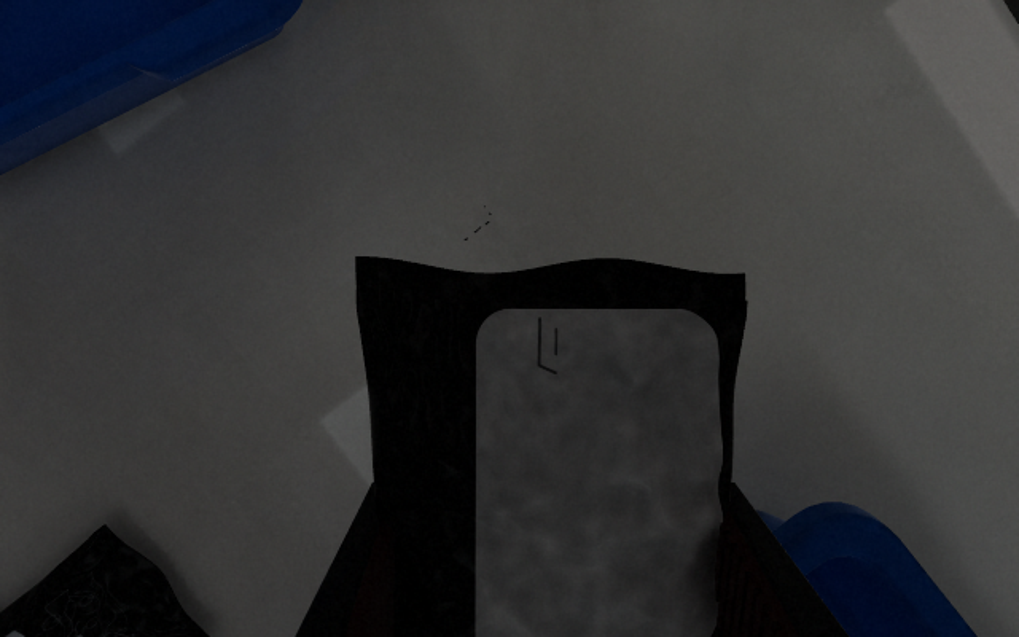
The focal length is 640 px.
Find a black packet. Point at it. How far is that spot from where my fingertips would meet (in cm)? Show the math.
Where the fingertips would meet: pixel (551, 515), depth ≈ 15.1 cm
Black packet: pixel (572, 395), depth ≈ 12.9 cm
Ahead = object depth - fingertip depth = 12.9 - 15.1 = -2.2 cm
Right of the fingertips ≈ 0.3 cm
Down from the fingertips ≈ -3.1 cm
Distance = √(ahead² + right² + down²) = √((-2.2)² + 0.3² + (-3.1)²) = 3.8 cm
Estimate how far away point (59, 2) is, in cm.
29.8
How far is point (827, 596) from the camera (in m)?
0.32
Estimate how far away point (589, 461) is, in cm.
12.7
